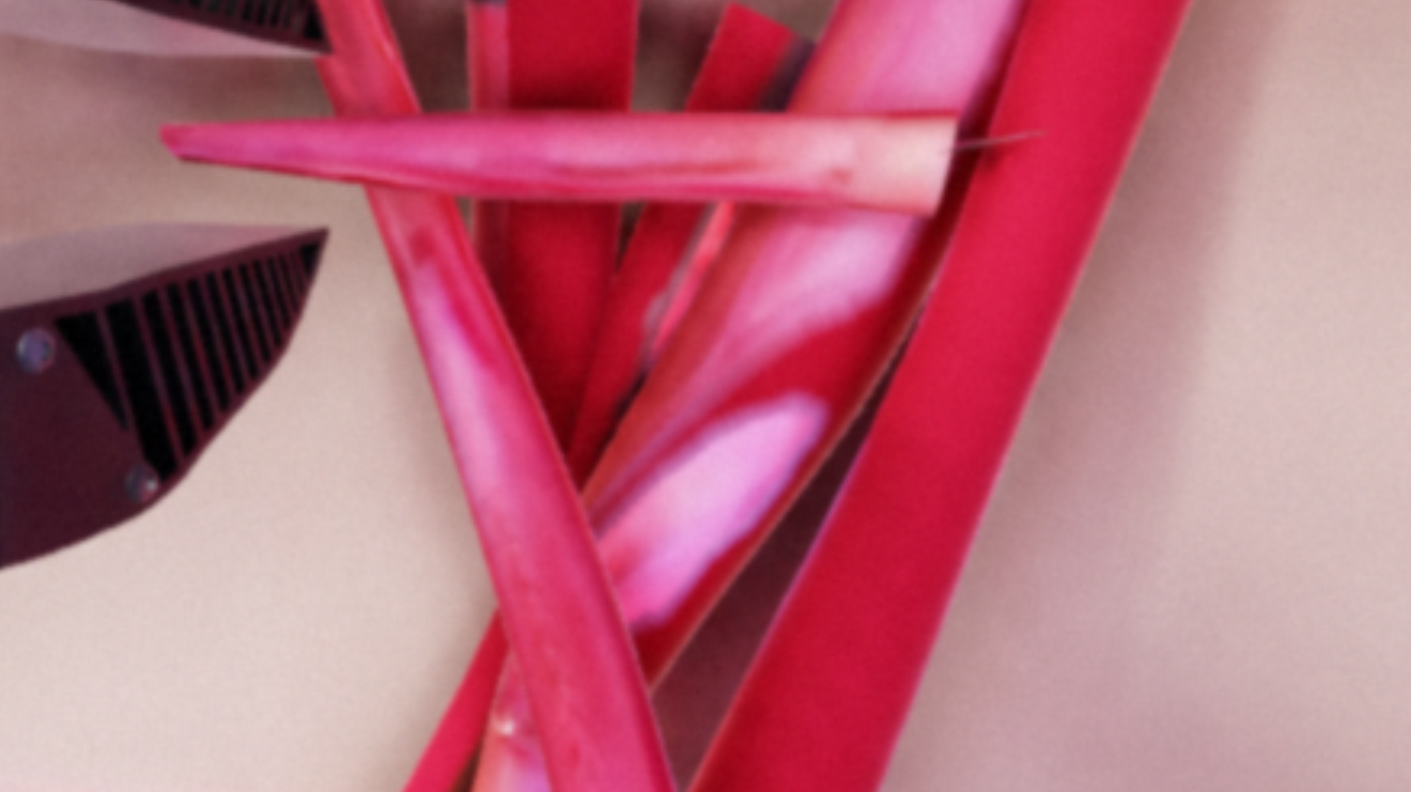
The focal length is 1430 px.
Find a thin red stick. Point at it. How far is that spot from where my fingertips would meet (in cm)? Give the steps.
Where the fingertips would meet: pixel (228, 140), depth ~ 17.9 cm
Thin red stick: pixel (729, 159), depth ~ 17.6 cm
Forward = object depth - fingertip depth = 17.6 - 17.9 = -0.3 cm
Right of the fingertips ~ 6.3 cm
Down from the fingertips ~ 0.3 cm
Straight-line distance = sqrt(forward**2 + right**2 + down**2) = sqrt((-0.3)**2 + 6.3**2 + 0.3**2) = 6.3 cm
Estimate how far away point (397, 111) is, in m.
0.186
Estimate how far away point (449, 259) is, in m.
0.180
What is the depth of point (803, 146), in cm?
17.6
